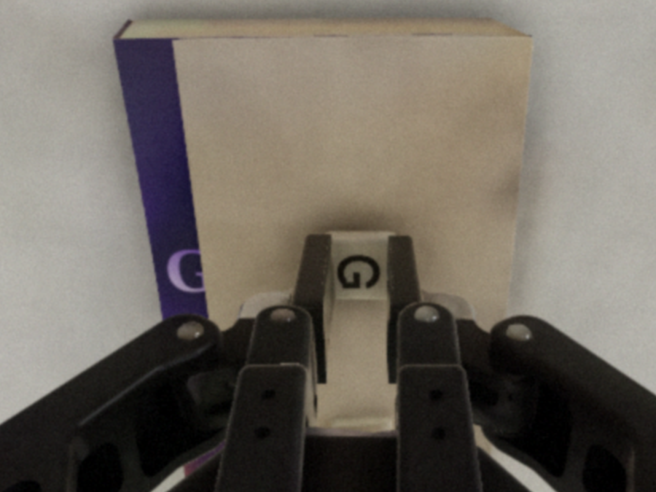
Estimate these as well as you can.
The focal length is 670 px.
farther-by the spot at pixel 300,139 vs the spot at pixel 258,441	7.4 cm
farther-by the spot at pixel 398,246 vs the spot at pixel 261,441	7.0 cm
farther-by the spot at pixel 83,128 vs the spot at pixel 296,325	7.2 cm
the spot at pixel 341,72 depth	16.7 cm
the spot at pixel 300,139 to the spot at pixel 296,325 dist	5.9 cm
